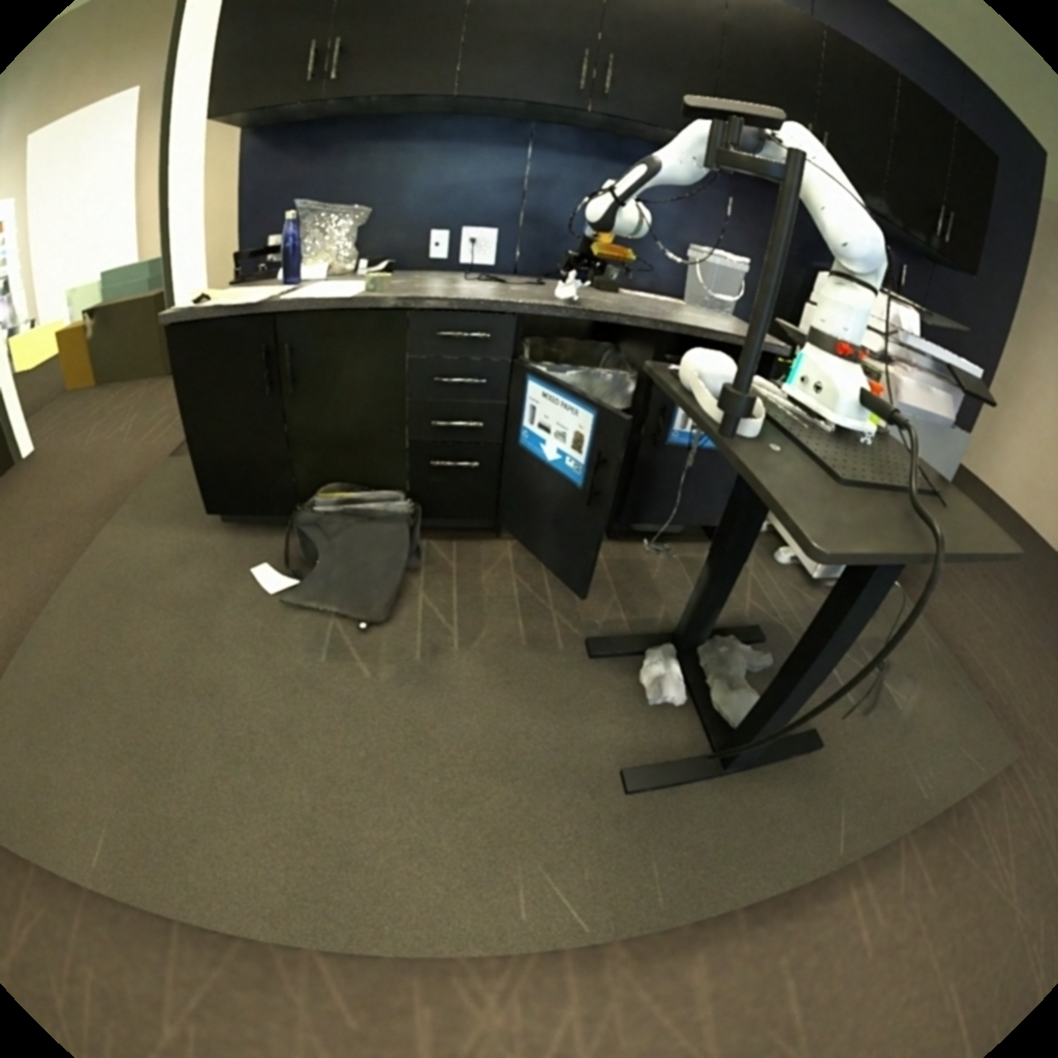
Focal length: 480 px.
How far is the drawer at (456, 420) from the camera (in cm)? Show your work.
Real size: about 30.6 cm
Opposite edges: (407, 419), (505, 422)
Apparent size = sqrt((505 - 407)^2 + (422 - 419)^2) = 98 px
Depth = focal length * real size / apparent size = 480 * 30.6 / 98 = 149.9 cm
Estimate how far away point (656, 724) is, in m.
1.179
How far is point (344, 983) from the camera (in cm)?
57.8
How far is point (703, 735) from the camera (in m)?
1.157
